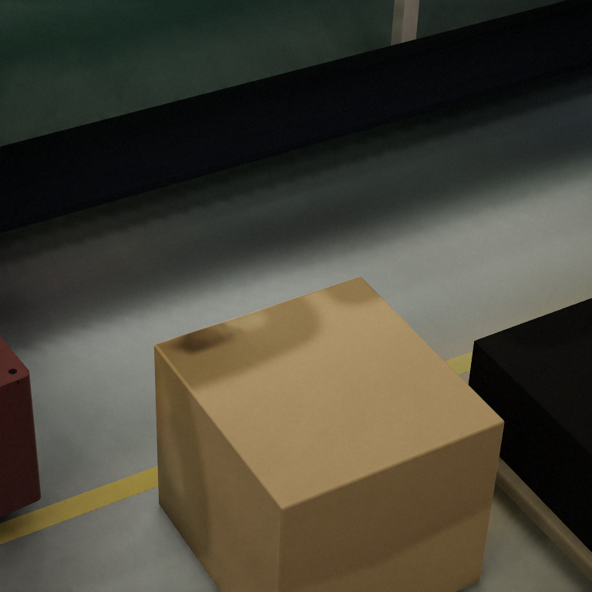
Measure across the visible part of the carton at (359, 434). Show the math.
Physical span ≈ 52.5 cm
Edge pixels: (156, 434), (502, 434)
Span in the image = 502 - 156 = 346 px
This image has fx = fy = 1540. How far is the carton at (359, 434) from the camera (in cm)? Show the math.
Distance = focal length × physical span / span in the image = 1540 × 52.5 / 346 = 233.7 cm
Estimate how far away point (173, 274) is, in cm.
294.0
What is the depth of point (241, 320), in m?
2.31
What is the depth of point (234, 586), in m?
2.25
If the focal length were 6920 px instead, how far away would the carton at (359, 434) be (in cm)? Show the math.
Distance = focal length × physical span / span in the image = 6920 × 52.5 / 346 = 1050.0 cm
